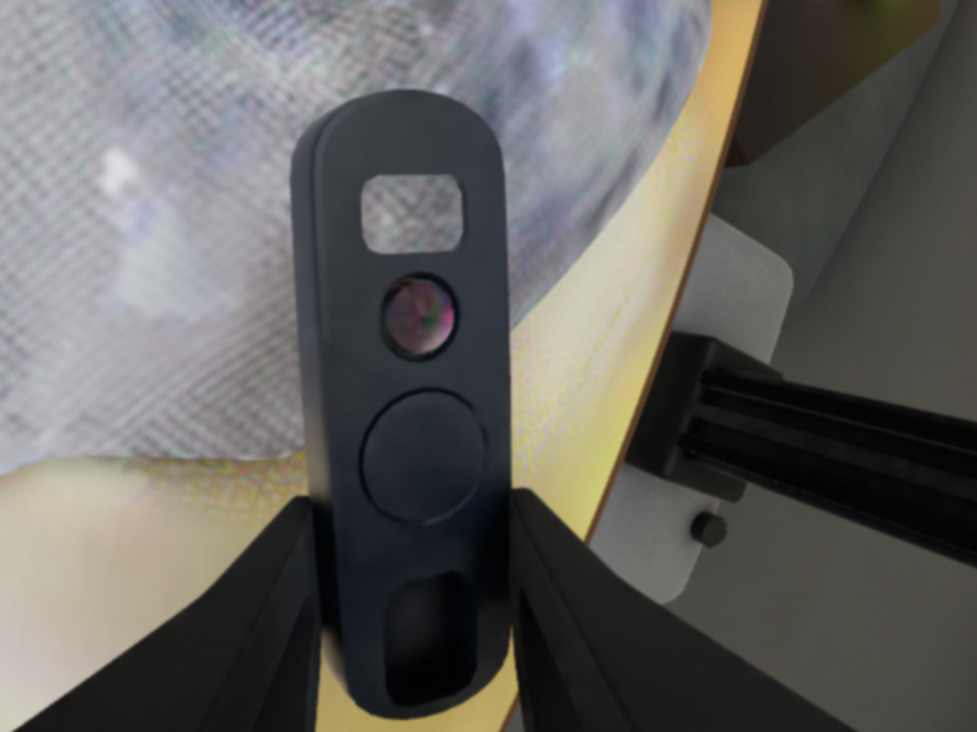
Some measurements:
* **width of the grey housing at (390, 474) in scene:** 1.1 inches
* **depth of the grey housing at (390, 474):** 4.1 inches
